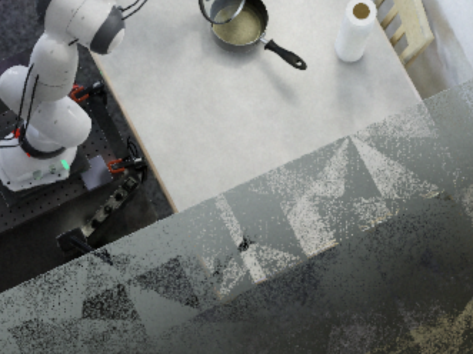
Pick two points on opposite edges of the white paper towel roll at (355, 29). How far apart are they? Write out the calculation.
Real span: about 8.4 cm
Edges: (340, 24), (370, 34)
Apparent span = sqrt((370 - 340)^2 + (34 - 24)^2) = 32 px
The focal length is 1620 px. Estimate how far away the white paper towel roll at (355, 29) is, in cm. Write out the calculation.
Depth = focal length * real span / apparent span = 1620 * 8.4 / 32 = 425.2 cm
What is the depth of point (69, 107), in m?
3.93
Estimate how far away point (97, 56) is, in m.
4.42
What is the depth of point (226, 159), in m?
4.39
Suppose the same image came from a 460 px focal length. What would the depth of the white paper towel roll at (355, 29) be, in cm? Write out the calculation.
Depth = focal length * real span / apparent span = 460 * 8.4 / 32 = 120.8 cm
